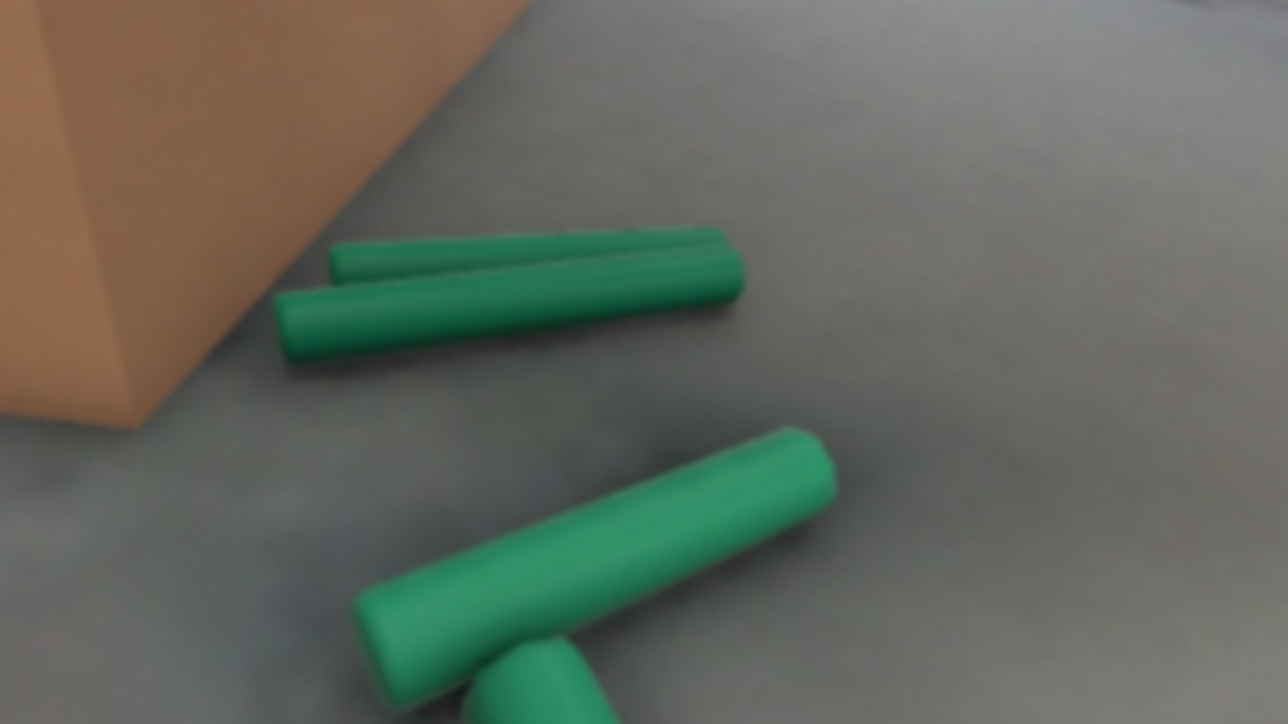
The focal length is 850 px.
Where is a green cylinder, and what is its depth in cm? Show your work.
Location: (673, 274)
Edges: (273, 313), (727, 245)
Size in pixels = sqrt((727 - 273)^2 + (313 - 245)^2) = 459 px
True size: about 7.3 cm
Distance = focal length * true size / size in pixels = 850 * 7.3 / 459 = 13.5 cm
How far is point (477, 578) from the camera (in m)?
0.087
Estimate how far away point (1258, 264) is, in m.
0.225
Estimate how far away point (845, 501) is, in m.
0.125
